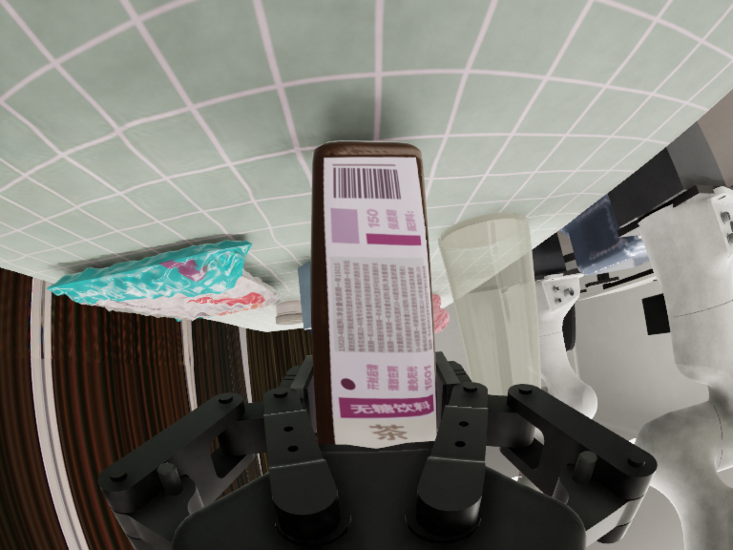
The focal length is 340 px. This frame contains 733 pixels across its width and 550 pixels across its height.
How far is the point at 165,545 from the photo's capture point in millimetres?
49

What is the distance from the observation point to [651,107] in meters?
0.136

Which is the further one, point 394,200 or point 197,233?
point 197,233

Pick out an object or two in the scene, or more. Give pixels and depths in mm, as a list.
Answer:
- dark brown bottle (395, 306): 123 mm
- clear glass vase (490, 248): 289 mm

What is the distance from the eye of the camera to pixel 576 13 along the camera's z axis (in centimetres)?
8.5

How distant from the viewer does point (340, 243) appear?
12.8 centimetres

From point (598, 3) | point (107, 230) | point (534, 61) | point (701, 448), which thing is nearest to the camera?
point (598, 3)

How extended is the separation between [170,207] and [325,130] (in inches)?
4.85

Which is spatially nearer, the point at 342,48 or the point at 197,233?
the point at 342,48

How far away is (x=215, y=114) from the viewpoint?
128 mm

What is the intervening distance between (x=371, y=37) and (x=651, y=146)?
0.228m

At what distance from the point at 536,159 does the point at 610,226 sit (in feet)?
1.596

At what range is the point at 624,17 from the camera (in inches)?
3.19

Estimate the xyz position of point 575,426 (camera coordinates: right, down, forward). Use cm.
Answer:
(5.8, 4.2, 7.5)

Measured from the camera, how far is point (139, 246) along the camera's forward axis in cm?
25.1

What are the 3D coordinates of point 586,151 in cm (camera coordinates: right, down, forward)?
(15.3, -8.6, 19.2)

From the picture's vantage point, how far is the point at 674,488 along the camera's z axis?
0.246 metres

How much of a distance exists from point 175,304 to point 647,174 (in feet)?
1.956
